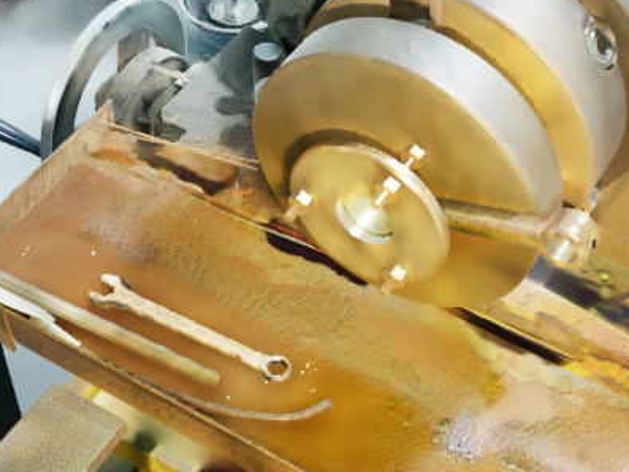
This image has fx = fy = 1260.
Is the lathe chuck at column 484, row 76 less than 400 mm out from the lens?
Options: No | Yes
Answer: No
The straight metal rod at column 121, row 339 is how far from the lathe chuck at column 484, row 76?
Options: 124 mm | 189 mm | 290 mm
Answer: 290 mm
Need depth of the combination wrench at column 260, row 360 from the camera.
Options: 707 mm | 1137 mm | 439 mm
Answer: 707 mm
